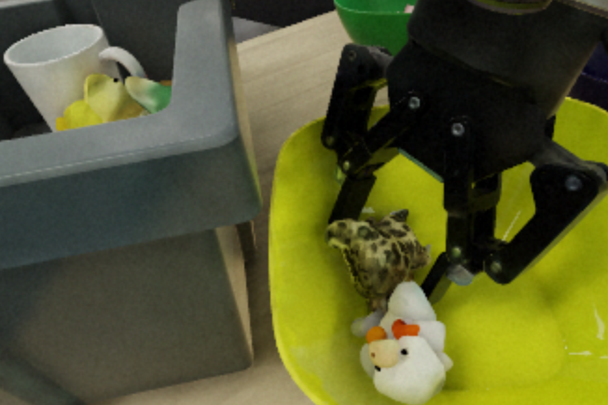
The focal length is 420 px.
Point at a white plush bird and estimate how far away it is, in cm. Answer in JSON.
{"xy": [403, 349], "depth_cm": 18.6}
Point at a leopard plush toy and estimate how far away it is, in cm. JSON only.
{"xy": [390, 241], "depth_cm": 23.4}
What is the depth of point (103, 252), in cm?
14.4
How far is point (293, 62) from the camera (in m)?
0.51
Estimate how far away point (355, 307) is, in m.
0.25
